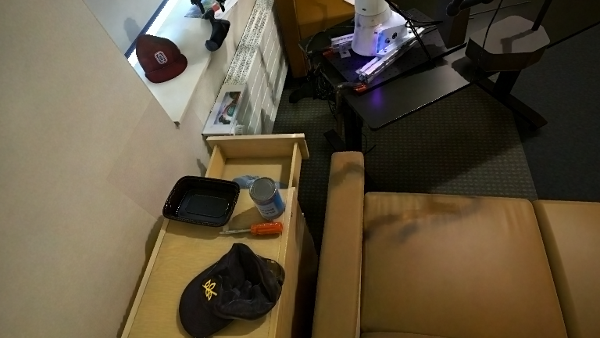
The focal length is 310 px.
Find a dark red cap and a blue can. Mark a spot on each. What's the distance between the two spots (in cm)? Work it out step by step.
Dark red cap: at (151, 48), depth ≈ 126.8 cm
Blue can: at (262, 195), depth ≈ 80.6 cm
Difference in the image plane ≈ 76.7 cm
Depth difference = 126.8 − 80.6 = 46.2 cm
Total distance = √(difference in the image plane² + depth difference²) = √(76.7² + 46.2²) = 89.5 cm
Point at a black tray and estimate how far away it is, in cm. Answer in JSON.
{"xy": [210, 206], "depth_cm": 94.1}
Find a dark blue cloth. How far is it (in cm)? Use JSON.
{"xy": [212, 42], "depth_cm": 133.3}
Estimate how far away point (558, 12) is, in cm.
116.1
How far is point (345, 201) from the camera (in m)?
0.92
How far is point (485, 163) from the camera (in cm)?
168.1
